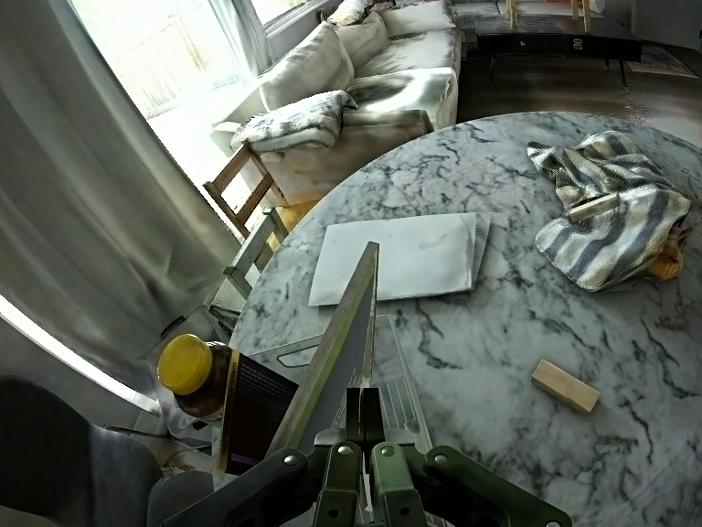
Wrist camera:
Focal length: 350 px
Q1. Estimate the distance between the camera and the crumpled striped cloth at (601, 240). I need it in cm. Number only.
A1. 36.9

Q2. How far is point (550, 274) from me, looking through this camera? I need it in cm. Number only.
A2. 40.2

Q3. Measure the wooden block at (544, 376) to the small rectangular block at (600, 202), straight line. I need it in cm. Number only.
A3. 24.3

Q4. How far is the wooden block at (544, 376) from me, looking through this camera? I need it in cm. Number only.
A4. 31.6

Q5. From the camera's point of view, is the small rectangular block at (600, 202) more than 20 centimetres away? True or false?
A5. true

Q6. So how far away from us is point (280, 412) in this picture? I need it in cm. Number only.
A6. 30.1

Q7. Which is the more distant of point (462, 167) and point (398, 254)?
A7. point (462, 167)

